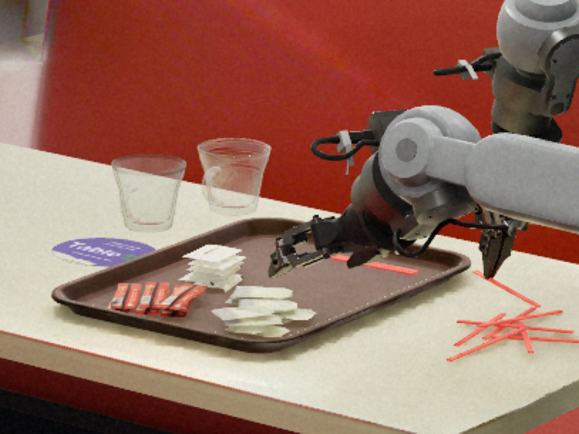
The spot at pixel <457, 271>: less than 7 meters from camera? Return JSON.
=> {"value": true}
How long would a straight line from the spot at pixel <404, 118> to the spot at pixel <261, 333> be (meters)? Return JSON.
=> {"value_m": 0.55}
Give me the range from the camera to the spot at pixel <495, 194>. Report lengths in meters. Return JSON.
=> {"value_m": 3.72}
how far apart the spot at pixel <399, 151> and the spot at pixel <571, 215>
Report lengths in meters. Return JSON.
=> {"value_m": 0.19}
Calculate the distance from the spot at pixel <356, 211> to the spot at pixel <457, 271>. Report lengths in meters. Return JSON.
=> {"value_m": 0.61}
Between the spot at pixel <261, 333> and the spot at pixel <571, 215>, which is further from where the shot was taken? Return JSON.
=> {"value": "spot at pixel <261, 333>"}
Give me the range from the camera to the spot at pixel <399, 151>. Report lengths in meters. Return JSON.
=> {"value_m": 3.78}
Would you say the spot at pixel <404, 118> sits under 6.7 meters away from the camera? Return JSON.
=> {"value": true}
